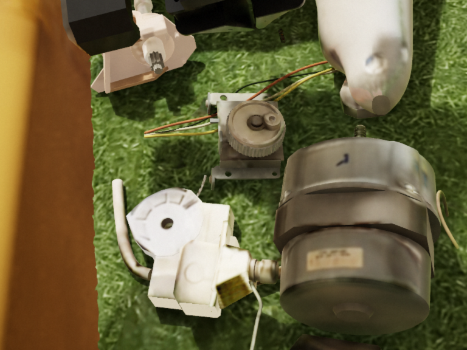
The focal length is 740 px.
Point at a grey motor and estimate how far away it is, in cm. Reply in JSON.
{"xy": [366, 228], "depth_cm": 34.6}
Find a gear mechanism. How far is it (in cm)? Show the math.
Position in the image: (251, 143)
Edge pixels: (218, 140), (283, 137)
Size in pixels = √((283 − 218)² + (140 − 137)²) = 65 px
Physical size ≈ 4.0 cm
Depth = focal length × physical size ÷ size in pixels = 740 × 4.0 ÷ 65 = 45.5 cm
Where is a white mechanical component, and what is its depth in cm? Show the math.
Position in the image: (191, 270)
Edge pixels: (159, 306), (237, 242)
Size in pixels = √((237 − 159)² + (306 − 242)²) = 101 px
Physical size ≈ 5.9 cm
Depth = focal length × physical size ÷ size in pixels = 740 × 5.9 ÷ 101 = 43.2 cm
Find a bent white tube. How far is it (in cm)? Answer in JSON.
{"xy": [118, 202], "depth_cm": 46.5}
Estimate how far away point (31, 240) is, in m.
0.586
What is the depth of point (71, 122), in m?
0.717
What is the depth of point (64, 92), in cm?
71.2
